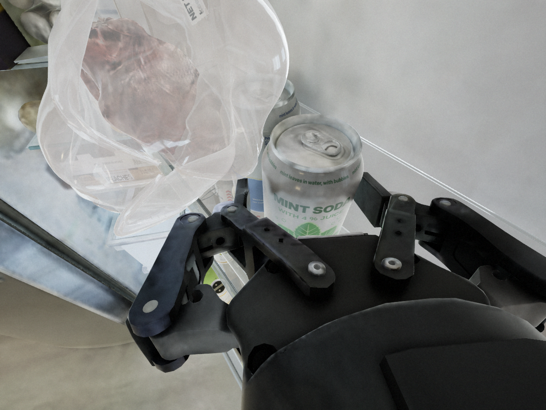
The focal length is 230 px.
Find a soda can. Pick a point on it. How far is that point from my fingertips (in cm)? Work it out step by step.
Where the fingertips would meet: pixel (300, 183), depth ≈ 17.2 cm
Soda can: pixel (306, 175), depth ≈ 12.7 cm
Ahead = object depth − fingertip depth = 12.7 − 17.2 = -4.5 cm
Right of the fingertips ≈ -0.2 cm
Down from the fingertips ≈ -0.1 cm
Distance = √(ahead² + right² + down²) = √((-4.5)² + (-0.2)² + (-0.1)²) = 4.5 cm
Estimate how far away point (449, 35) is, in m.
0.111
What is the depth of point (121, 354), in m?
1.080
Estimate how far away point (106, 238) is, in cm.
77.9
